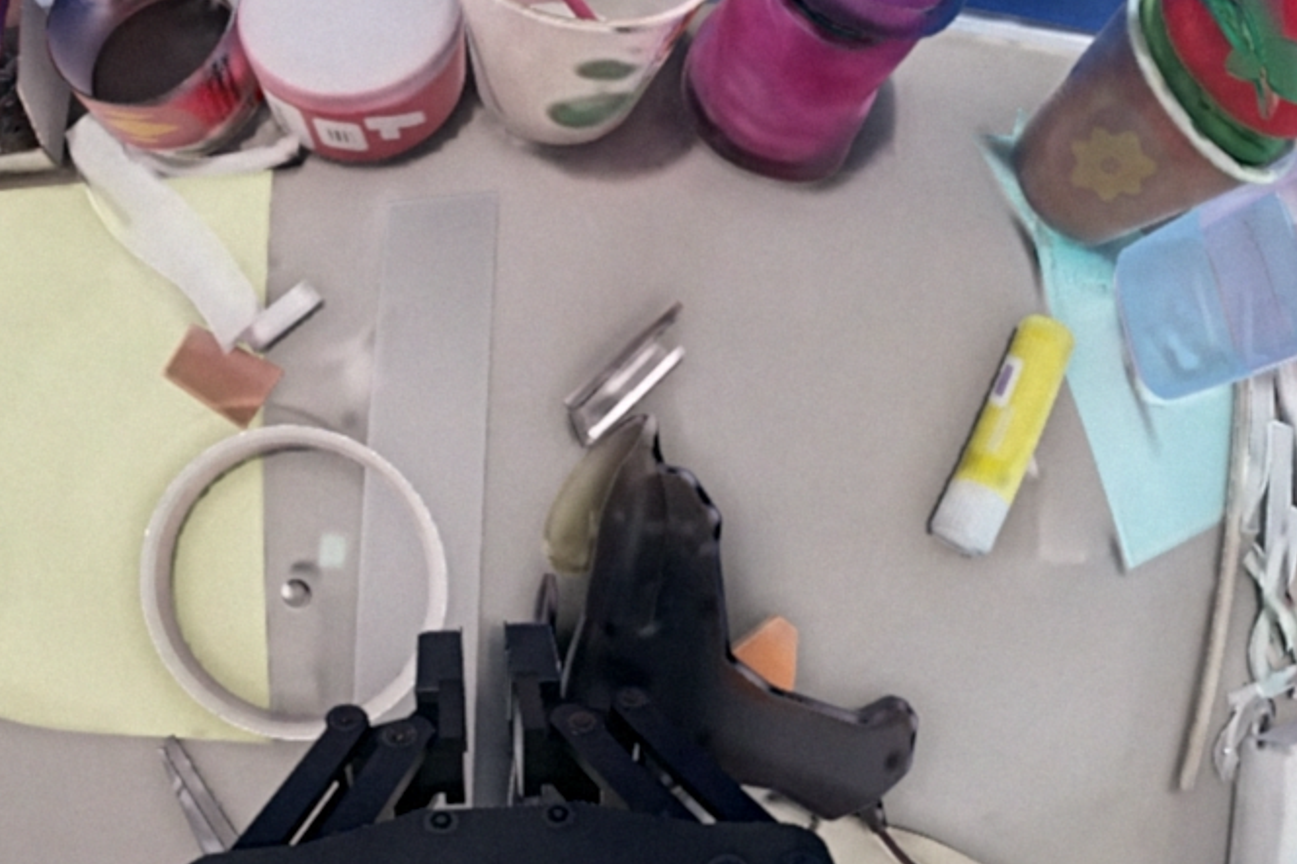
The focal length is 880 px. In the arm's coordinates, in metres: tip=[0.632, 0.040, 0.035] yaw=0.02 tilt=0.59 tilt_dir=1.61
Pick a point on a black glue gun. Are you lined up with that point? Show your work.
Black glue gun: at (788, 753)
Where the gripper would land: (481, 610)
Error right in the picture ≈ 0.083 m
Error up in the picture ≈ -0.048 m
Picture right, in the arm's axes = (cos(yaw), sin(yaw)) = (cos(0.02), sin(0.02)) = (1.000, 0.020)
Picture up, in the arm's axes = (-sin(yaw), cos(yaw)) = (-0.020, 1.000)
Move = error right × picture right + error up × picture up = 0.083 × (1.000, 0.020) + (-0.048) × (-0.020, 1.000) = (0.084, -0.046) m
New position = tip + move = (0.632, 0.040) + (0.084, -0.046) = (0.716, -0.006) m
Length of the move = √(0.084² + (-0.046)²) = 0.096 m
Lined up (within 0.02 m)? 0.096 ≥ 0.02, so no
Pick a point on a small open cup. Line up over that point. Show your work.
Small open cup: at (170, 18)
Where the gripper would land: (481, 610)
Error right in the picture ≈ -0.097 m
Error up in the picture ≈ 0.192 m
Picture right, in the arm's axes = (cos(yaw), sin(yaw)) = (cos(0.02), sin(0.02)) = (1.000, 0.020)
Picture up, in the arm's axes = (-sin(yaw), cos(yaw)) = (-0.020, 1.000)
Move = error right × picture right + error up × picture up = -0.097 × (1.000, 0.020) + 0.192 × (-0.020, 1.000) = (-0.101, 0.190) m
New position = tip + move = (0.632, 0.040) + (-0.101, 0.190) = (0.531, 0.230) m
Length of the move = √((-0.101)² + 0.190²) = 0.215 m
Already lined up (within 0.02 m)? 0.215 ≥ 0.02, so no
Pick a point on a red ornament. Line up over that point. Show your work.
Red ornament: at (1294, 20)
Where the gripper would land: (481, 610)
Error right in the picture ≈ 0.214 m
Error up in the picture ≈ 0.124 m
Picture right, in the arm's axes = (cos(yaw), sin(yaw)) = (cos(0.02), sin(0.02)) = (1.000, 0.020)
Picture up, in the arm's axes = (-sin(yaw), cos(yaw)) = (-0.020, 1.000)
Move = error right × picture right + error up × picture up = 0.214 × (1.000, 0.020) + 0.124 × (-0.020, 1.000) = (0.212, 0.128) m
New position = tip + move = (0.632, 0.040) + (0.212, 0.128) = (0.844, 0.168) m
Length of the move = √(0.212² + 0.128²) = 0.248 m
Already lined up (within 0.02 m)? 0.248 ≥ 0.02, so no
